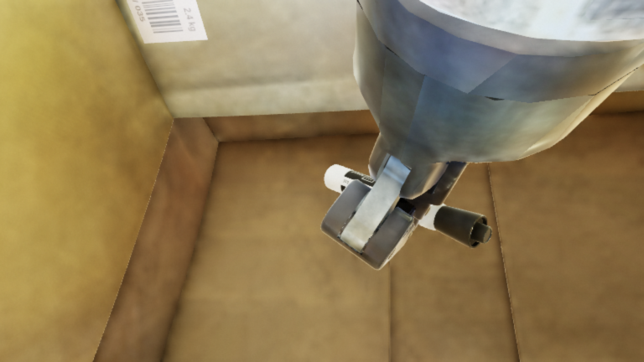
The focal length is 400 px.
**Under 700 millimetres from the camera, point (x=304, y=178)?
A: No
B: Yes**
B

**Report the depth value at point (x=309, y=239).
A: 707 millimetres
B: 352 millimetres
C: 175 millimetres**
B

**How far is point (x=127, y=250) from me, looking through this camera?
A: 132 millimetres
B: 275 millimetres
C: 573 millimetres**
B

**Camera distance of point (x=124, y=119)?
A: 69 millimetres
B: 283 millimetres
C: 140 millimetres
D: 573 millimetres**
B

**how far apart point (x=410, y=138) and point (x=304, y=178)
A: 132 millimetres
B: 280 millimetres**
B

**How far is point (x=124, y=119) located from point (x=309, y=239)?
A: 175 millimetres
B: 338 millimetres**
A

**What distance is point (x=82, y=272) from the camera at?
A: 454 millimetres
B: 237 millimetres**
B

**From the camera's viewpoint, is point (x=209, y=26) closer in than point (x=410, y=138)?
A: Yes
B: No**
B

